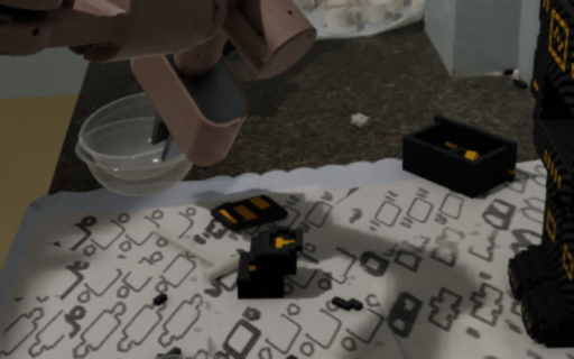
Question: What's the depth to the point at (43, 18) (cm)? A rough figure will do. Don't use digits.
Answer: Fifty-four centimetres.

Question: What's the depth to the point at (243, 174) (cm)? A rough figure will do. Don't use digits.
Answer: One hundred eighteen centimetres.

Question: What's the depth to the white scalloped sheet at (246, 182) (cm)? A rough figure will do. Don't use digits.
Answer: One hundred sixteen centimetres.

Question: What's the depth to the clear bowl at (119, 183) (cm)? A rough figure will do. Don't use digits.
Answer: One hundred ten centimetres.

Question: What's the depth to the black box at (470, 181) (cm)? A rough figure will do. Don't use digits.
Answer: One hundred nine centimetres.

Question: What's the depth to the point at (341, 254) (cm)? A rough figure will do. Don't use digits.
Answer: One hundred centimetres.

